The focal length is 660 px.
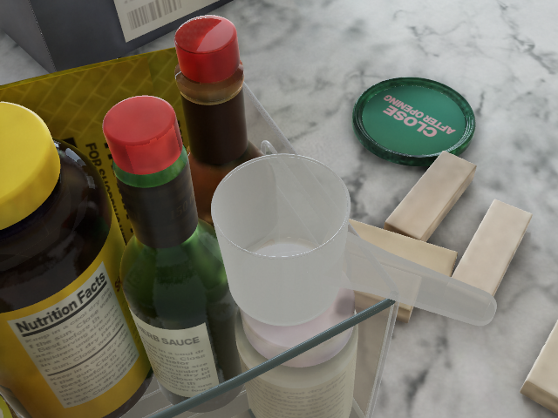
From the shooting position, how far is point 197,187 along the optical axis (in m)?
0.287

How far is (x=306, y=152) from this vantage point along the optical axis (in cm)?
46.1

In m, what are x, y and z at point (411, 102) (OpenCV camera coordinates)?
(0.097, -0.078, 0.485)

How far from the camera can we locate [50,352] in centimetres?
26.6

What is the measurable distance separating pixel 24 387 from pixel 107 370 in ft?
0.115

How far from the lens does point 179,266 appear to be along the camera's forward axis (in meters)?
0.253

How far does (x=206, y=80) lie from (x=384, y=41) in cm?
32.9

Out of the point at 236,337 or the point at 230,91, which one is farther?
the point at 236,337

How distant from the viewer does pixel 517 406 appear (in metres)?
0.339

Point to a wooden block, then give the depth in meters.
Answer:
[500,234], 0.392 meters

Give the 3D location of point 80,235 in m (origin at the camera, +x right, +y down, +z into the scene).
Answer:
(-0.073, 0.010, 0.243)

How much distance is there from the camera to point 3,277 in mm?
230

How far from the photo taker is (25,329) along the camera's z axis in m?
0.251

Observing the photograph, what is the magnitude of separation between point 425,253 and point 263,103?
7.14 inches

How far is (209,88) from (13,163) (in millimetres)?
74

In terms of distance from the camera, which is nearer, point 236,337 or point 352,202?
point 236,337

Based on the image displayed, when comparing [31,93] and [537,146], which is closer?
[31,93]

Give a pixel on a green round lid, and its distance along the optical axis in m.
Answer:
(387, 123), 0.471 m

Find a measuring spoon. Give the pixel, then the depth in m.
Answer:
[281, 294], 0.233 m

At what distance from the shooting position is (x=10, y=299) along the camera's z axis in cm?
23.6
